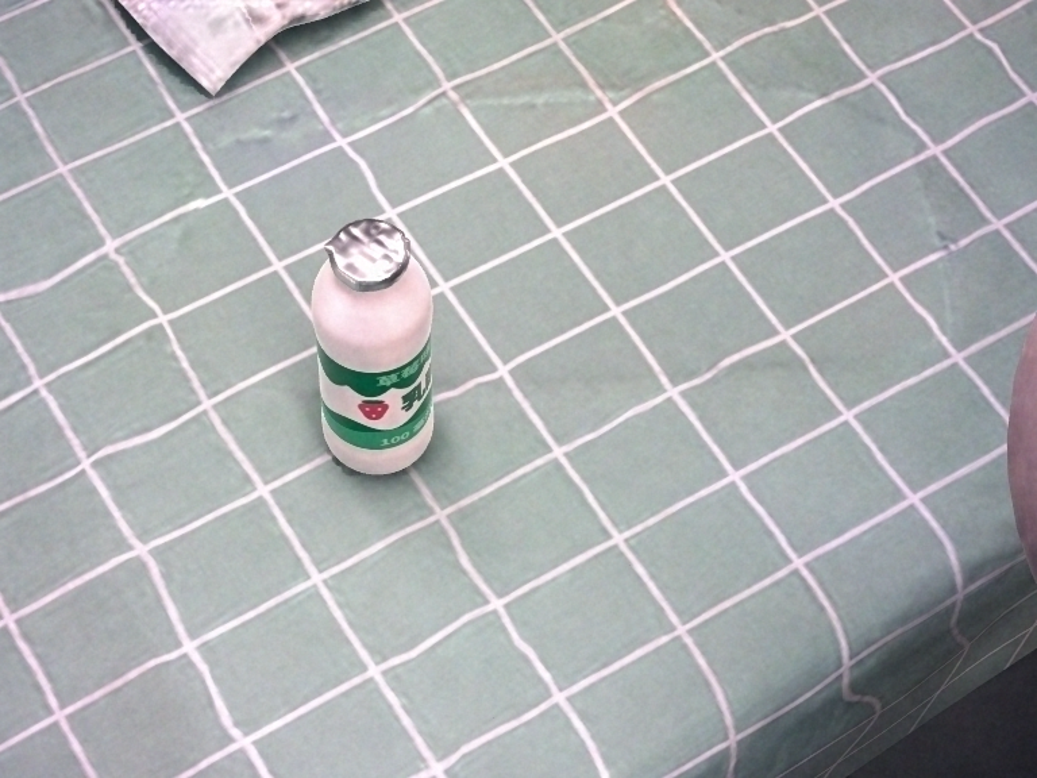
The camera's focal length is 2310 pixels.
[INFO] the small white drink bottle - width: 3.6 cm
